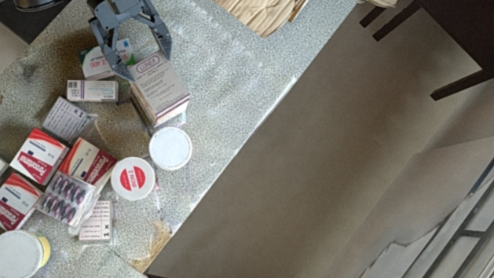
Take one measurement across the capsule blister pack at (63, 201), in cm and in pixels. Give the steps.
Physical span ≈ 9.9 cm
Endpoints: (44, 192), (91, 215)
Apparent span = √((91 - 44)² + (215 - 192)²) = 52 px
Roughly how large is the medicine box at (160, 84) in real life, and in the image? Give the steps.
Physical span ≈ 10.2 cm
Endpoints: (143, 59), (174, 106)
Apparent span = √((174 - 143)² + (106 - 59)²) = 56 px
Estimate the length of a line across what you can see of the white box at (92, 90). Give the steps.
Physical span ≈ 10.1 cm
Endpoints: (66, 90), (118, 91)
Apparent span = √((118 - 66)² + (91 - 90)²) = 52 px
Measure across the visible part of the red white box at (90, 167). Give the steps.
Physical span ≈ 9.2 cm
Endpoints: (68, 153), (108, 179)
Apparent span = √((108 - 68)² + (179 - 153)²) = 48 px
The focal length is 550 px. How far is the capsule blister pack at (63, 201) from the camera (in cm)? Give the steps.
Distance from the camera = focal length · physical span / apparent span = 550 · 9.9 / 52 = 104.7 cm
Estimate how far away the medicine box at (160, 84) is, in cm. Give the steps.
Distance from the camera = focal length · physical span / apparent span = 550 · 10.2 / 56 = 100.2 cm
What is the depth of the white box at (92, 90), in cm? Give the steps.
Distance from the camera = focal length · physical span / apparent span = 550 · 10.1 / 52 = 106.8 cm
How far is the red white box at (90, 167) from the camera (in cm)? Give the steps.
Distance from the camera = focal length · physical span / apparent span = 550 · 9.2 / 48 = 105.4 cm
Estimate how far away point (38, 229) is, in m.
1.098
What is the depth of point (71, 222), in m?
1.056
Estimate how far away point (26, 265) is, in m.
0.965
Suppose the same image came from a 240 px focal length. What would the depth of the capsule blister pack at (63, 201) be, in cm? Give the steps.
Distance from the camera = focal length · physical span / apparent span = 240 · 9.9 / 52 = 45.7 cm
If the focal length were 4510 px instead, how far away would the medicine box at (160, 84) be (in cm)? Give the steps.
Distance from the camera = focal length · physical span / apparent span = 4510 · 10.2 / 56 = 821.5 cm
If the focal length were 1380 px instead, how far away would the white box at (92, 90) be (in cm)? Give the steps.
Distance from the camera = focal length · physical span / apparent span = 1380 · 10.1 / 52 = 268.0 cm
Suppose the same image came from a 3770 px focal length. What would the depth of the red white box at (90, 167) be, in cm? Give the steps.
Distance from the camera = focal length · physical span / apparent span = 3770 · 9.2 / 48 = 722.6 cm
